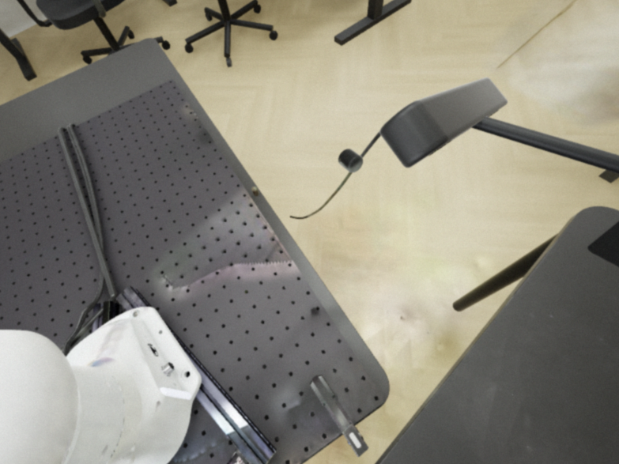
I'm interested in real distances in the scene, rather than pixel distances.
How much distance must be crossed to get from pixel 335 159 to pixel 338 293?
679 mm

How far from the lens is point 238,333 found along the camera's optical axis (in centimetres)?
52.6

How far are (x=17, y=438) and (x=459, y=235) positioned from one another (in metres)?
1.47

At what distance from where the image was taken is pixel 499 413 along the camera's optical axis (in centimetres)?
49.6

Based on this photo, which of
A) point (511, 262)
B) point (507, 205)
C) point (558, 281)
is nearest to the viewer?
point (558, 281)

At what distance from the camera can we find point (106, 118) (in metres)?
0.76

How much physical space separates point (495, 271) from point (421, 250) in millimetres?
274

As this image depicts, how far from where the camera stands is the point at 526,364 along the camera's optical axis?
521mm

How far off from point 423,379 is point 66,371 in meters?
1.22

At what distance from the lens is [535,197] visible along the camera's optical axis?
145.9cm

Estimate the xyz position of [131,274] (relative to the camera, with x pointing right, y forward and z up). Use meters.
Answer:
(-0.342, 0.578, -0.080)

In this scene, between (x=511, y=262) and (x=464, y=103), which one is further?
(x=511, y=262)

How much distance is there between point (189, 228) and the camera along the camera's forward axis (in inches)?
24.17

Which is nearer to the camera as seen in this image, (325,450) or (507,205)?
(325,450)

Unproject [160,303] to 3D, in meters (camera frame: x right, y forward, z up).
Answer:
(-0.271, 0.552, -0.127)

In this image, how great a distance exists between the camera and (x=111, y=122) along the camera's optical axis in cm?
75.6

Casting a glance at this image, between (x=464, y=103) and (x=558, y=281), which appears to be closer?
(x=464, y=103)

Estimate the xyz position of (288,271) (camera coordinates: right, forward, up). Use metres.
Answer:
(-0.043, 0.568, -0.068)

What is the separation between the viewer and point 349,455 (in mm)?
1099

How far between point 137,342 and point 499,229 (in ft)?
4.66

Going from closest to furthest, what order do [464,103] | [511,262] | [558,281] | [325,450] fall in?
[464,103] → [558,281] → [325,450] → [511,262]

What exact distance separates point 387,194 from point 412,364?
0.71 m

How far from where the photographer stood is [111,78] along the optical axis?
2.799ft
